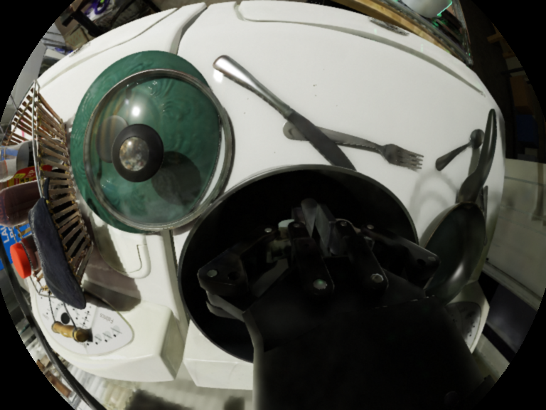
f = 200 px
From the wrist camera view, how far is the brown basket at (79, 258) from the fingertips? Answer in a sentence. The brown basket at (79, 258) is located 15.1 inches from the end effector's fingertips.
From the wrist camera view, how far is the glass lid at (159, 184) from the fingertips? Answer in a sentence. The glass lid at (159, 184) is located 5.9 inches from the end effector's fingertips.
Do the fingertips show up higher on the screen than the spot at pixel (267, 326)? Yes.
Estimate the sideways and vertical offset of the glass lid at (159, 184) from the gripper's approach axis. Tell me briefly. Go 5.8 inches left and 1.0 inches up.
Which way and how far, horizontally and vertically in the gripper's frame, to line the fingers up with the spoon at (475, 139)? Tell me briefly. Shift 13.3 inches right and 4.1 inches up.
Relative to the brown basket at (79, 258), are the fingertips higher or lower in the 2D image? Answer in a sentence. The fingertips are higher in the 2D image.
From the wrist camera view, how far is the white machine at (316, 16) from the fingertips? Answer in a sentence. The white machine at (316, 16) is located 12.0 inches from the end effector's fingertips.
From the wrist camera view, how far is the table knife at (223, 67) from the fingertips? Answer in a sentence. The table knife at (223, 67) is located 7.4 inches from the end effector's fingertips.
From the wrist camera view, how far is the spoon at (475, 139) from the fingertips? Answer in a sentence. The spoon at (475, 139) is located 14.3 inches from the end effector's fingertips.
